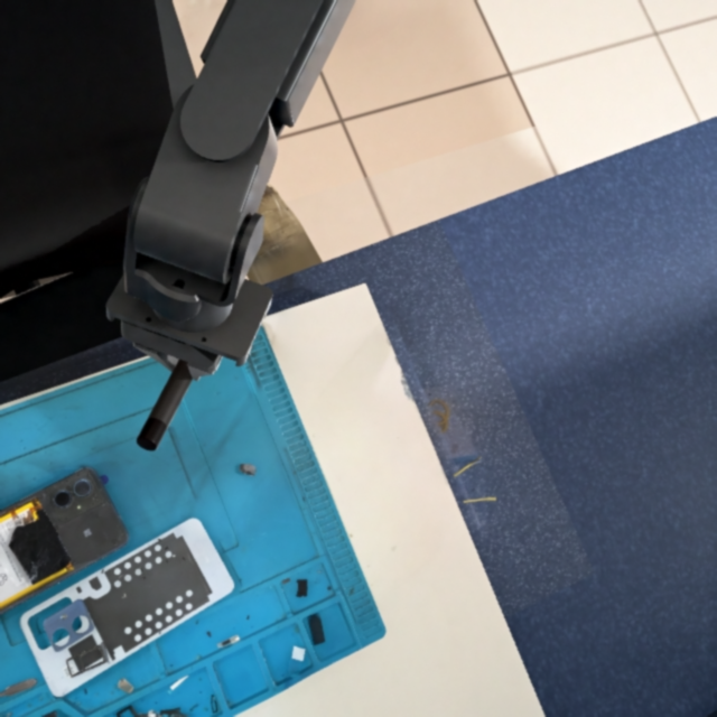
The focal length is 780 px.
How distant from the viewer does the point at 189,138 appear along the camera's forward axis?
1.459 ft

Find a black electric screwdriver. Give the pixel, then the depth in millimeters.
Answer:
[154, 422], 579 millimeters

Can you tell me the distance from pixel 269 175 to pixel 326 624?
39.4cm

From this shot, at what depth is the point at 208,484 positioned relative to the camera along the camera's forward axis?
685 mm

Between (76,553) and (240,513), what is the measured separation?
137 mm

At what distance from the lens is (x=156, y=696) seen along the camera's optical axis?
2.096 ft

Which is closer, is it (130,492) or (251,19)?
(251,19)

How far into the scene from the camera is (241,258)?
1.538ft

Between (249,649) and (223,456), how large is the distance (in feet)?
0.542

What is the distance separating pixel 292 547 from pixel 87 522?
0.174 meters

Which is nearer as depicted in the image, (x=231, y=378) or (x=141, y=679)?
(x=141, y=679)

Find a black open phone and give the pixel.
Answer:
[54, 540]

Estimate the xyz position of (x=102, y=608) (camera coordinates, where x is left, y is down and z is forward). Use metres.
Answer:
(0.210, 0.206, 0.640)

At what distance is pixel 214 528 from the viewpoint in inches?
26.68

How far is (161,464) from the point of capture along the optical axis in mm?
679

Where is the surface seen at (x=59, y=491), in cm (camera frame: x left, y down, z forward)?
(24.7, 11.0, 64.5)

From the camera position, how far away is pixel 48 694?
24.36 inches

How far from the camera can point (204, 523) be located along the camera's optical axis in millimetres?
677

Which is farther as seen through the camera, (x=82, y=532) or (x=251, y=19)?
(x=82, y=532)
